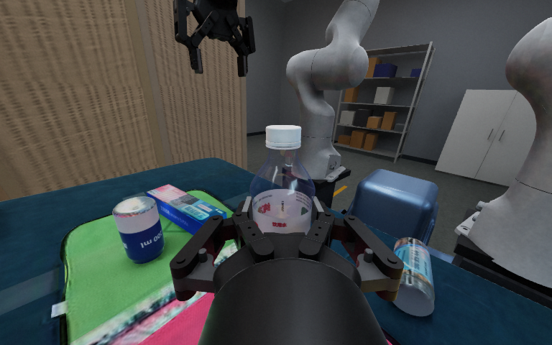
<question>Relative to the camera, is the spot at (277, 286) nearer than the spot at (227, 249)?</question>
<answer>Yes.</answer>
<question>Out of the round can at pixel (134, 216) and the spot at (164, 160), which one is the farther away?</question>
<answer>spot at (164, 160)</answer>
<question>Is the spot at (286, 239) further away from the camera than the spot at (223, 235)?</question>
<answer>No.</answer>
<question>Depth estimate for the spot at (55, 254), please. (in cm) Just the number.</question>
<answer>32.3</answer>
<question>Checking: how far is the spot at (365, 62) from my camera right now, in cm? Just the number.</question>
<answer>46.6</answer>
